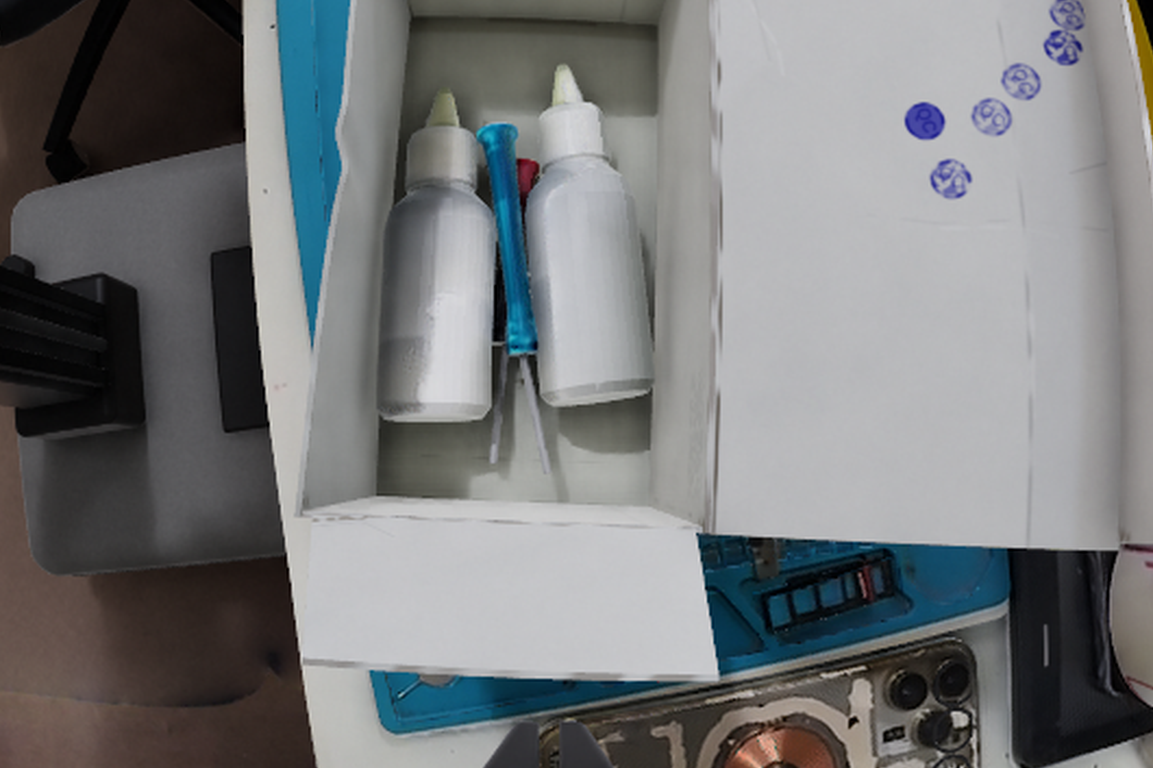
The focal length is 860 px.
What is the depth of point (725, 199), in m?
0.186
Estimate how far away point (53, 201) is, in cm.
87.8
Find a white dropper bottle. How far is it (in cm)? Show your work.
Location: (562, 227)
Endpoints: (573, 163), (599, 402)
Size in pixels = sqrt((599 - 573)^2 + (402 - 163)^2) = 240 px
True size: about 7.3 cm
Distance = focal length * true size / size in pixels = 860 * 7.3 / 240 = 26.2 cm
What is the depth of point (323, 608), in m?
0.152
